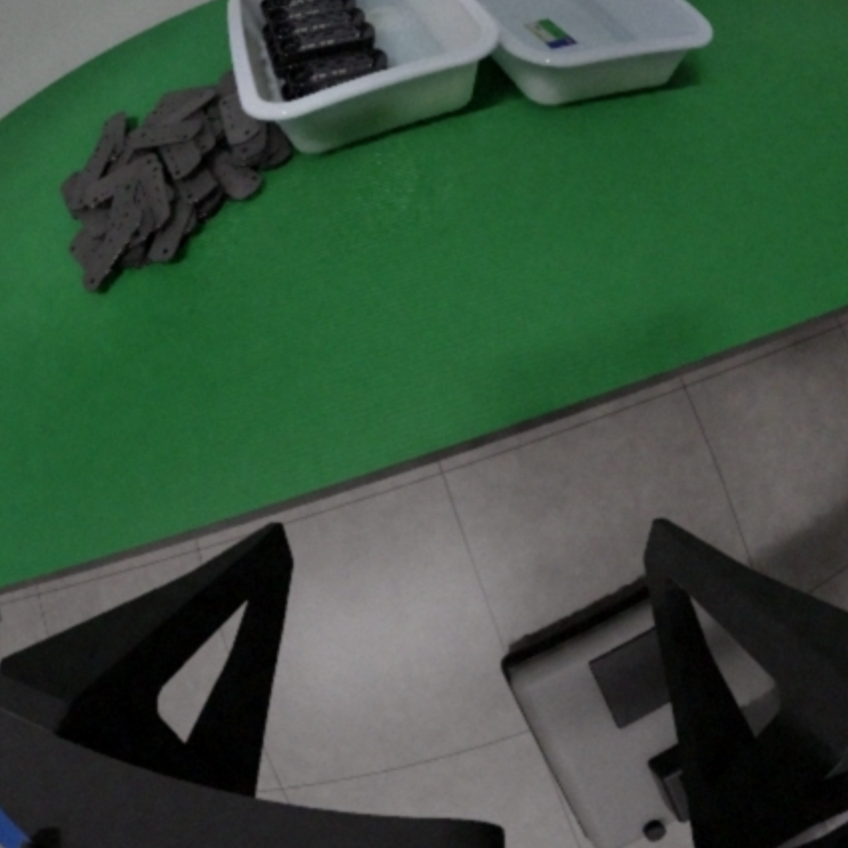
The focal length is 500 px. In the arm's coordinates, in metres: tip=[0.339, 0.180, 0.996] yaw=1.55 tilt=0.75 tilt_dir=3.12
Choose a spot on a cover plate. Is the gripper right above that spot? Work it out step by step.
Cover plate: at (178, 226)
Spot straight below the gripper: (467, 540)
Error right in the picture ~ -0.237 m
Error up in the picture ~ 0.240 m
Picture right, in the arm's axes = (cos(yaw), sin(yaw)) = (cos(1.55), sin(1.55)) = (0.021, 1.000)
Picture up, in the arm's axes = (-sin(yaw), cos(yaw)) = (-1.000, 0.021)
Move = error right * picture right + error up * picture up = -0.237 * (0.021, 1.000) + 0.240 * (-1.000, 0.021) = (-0.245, -0.232) m
Target = tip + move = (0.339, 0.180) + (-0.245, -0.232) = (0.094, -0.052) m
Distance to move = sqrt((-0.245)**2 + (-0.232)**2) = 0.337 m
Lined up (within 0.02 m)? 0.337 >= 0.02, so no
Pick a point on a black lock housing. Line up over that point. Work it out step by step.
Black lock housing: at (342, 34)
Spot straight below the gripper: (467, 540)
Error right in the picture ~ -0.103 m
Error up in the picture ~ 0.402 m
Picture right, in the arm's axes = (cos(yaw), sin(yaw)) = (cos(1.55), sin(1.55)) = (0.021, 1.000)
Picture up, in the arm's axes = (-sin(yaw), cos(yaw)) = (-1.000, 0.021)
Move = error right * picture right + error up * picture up = -0.103 * (0.021, 1.000) + 0.402 * (-1.000, 0.021) = (-0.404, -0.095) m
Target = tip + move = (0.339, 0.180) + (-0.404, -0.095) = (-0.065, 0.085) m
Distance to move = sqrt((-0.404)**2 + (-0.095)**2) = 0.415 m
Lined up before moving (within 0.02 m)? 0.415 >= 0.02, so no
